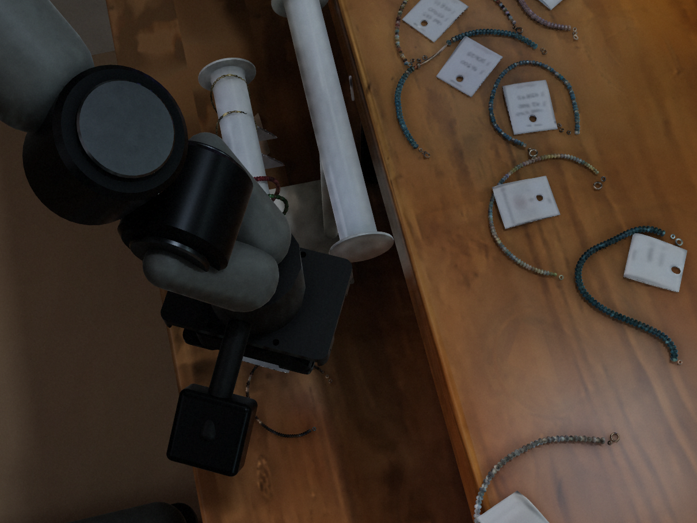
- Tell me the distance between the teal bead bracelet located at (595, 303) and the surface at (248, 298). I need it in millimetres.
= 231
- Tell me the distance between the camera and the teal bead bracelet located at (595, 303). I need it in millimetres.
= 679
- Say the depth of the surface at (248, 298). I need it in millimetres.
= 576
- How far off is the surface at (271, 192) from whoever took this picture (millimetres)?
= 935
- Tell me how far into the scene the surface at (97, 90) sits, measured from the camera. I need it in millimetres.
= 484
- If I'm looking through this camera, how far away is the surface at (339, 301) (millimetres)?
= 642
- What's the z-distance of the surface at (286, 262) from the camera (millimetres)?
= 603
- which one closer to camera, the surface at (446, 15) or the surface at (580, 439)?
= surface at (580, 439)
